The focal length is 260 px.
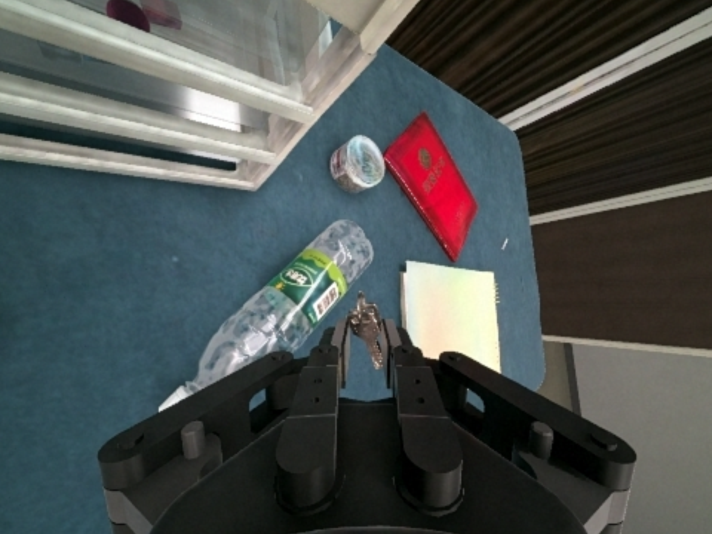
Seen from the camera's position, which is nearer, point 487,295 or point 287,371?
point 287,371

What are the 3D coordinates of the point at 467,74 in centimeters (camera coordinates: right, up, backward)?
(30.0, 51.3, -70.2)

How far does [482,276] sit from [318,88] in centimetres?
48.6

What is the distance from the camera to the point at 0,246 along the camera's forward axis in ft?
0.57

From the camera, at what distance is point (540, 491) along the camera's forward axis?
0.05 m

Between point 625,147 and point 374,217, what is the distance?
2.752ft

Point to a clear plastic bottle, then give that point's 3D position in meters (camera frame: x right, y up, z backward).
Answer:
(238, 347), at (-0.088, -0.061, -0.199)

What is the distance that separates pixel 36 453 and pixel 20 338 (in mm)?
73

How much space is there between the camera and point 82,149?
194 mm

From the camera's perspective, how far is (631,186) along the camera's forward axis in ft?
2.66

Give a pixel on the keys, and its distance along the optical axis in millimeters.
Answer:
(370,327), 146 millimeters

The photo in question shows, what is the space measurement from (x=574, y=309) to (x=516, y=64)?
914 millimetres

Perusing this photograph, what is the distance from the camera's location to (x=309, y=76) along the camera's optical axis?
156 millimetres

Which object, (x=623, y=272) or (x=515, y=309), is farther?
(x=623, y=272)

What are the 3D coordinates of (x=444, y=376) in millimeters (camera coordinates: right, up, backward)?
(35, -43, -102)

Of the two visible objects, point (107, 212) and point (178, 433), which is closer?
point (178, 433)

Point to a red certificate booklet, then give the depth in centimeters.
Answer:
(410, 153), 41.3 centimeters

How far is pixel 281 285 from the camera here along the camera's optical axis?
0.23m

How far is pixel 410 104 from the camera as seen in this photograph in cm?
44.6

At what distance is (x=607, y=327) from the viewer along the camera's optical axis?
0.96m
